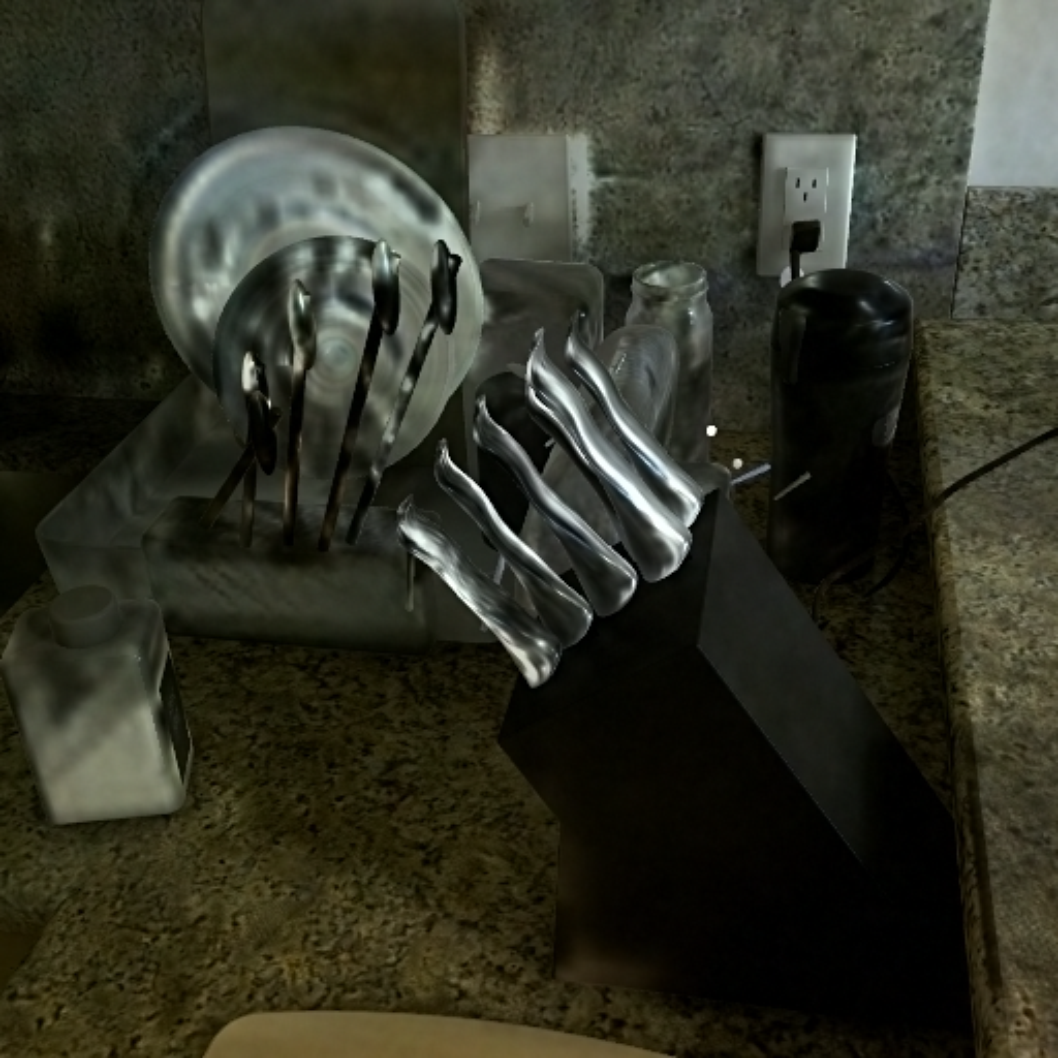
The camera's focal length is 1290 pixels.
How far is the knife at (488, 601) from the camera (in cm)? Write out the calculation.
Actual size ≈ 10.5 cm
Edge pixels: (401, 505), (553, 672)
Size in the image = √((553 - 401)² + (672 - 505)²) = 226 px
Depth = focal length · actual size / size in the image = 1290 · 10.5 / 226 = 59.9 cm
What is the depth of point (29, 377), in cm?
128.1
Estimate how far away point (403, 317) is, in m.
0.931
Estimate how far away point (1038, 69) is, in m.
0.969
